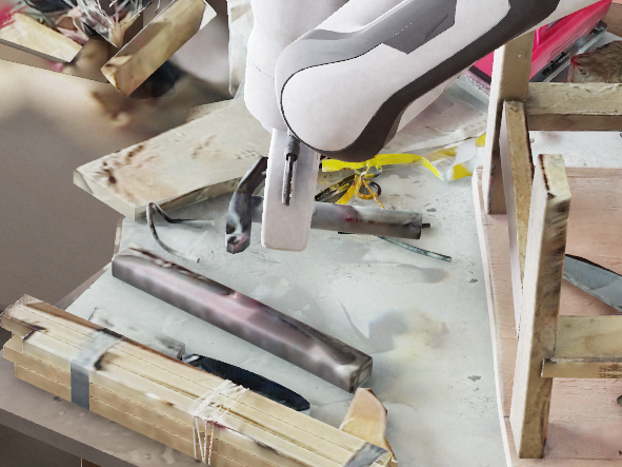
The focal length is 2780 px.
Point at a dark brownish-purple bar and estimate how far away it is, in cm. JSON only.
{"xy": [338, 358], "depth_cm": 215.4}
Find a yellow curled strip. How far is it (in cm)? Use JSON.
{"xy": [454, 173], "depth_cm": 235.5}
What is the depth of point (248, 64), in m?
2.132
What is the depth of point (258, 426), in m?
2.065
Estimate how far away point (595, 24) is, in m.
2.498
